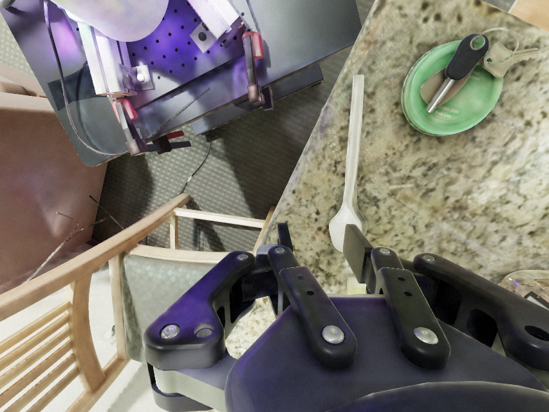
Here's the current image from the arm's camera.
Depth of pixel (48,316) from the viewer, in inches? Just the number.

23.5

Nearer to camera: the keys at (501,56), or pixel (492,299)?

pixel (492,299)

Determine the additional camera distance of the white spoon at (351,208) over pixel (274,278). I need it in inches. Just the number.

5.0

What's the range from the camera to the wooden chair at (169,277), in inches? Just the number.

28.0

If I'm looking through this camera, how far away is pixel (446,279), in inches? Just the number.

4.2

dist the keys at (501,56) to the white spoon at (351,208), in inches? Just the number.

6.2

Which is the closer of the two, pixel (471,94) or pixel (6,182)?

pixel (471,94)

